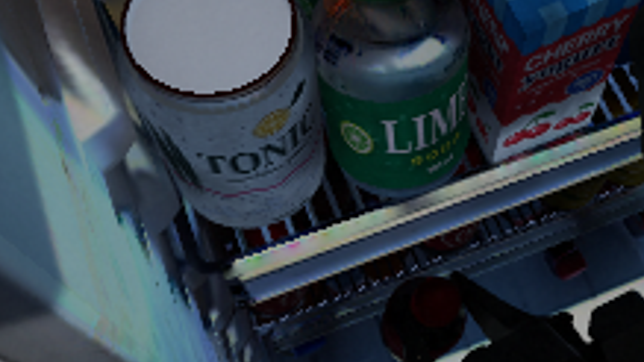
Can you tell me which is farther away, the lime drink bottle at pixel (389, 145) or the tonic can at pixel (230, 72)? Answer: the lime drink bottle
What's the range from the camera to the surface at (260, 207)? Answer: 30.1 centimeters
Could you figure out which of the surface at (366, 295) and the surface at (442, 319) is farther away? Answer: the surface at (366, 295)
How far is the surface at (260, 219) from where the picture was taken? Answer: 31.2 centimeters
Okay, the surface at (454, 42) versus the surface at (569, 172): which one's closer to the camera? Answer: the surface at (454, 42)
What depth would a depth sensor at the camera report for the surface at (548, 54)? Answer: 25.8 centimeters
